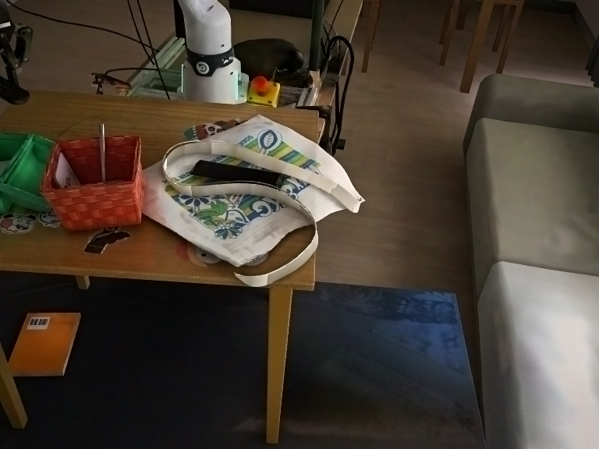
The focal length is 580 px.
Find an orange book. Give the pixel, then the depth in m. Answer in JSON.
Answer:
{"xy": [44, 356], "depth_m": 1.292}

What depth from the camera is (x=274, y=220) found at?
2.939ft

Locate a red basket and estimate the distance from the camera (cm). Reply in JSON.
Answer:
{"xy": [78, 213], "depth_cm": 82.5}

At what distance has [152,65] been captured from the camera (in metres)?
1.707

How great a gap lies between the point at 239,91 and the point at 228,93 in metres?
0.070

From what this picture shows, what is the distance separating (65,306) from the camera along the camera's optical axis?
1.423 metres

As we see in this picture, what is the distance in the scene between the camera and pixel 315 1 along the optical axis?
1.503m

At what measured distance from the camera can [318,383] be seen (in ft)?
4.262

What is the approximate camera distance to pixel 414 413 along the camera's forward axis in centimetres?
125.5

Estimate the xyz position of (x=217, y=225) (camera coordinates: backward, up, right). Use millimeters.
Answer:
(-877, -2, -125)

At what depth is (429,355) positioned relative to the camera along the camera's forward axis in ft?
4.517

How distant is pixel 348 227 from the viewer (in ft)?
7.877

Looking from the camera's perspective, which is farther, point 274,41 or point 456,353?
point 274,41

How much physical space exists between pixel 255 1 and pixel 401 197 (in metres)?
1.039

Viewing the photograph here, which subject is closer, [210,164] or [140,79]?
[210,164]

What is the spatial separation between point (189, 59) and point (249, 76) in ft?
1.166

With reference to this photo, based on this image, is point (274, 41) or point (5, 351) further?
point (274, 41)

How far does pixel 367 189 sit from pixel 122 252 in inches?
74.42

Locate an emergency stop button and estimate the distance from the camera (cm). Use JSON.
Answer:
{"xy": [261, 95], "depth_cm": 155.8}

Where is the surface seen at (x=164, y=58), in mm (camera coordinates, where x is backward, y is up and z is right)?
(-1730, 497, -406)
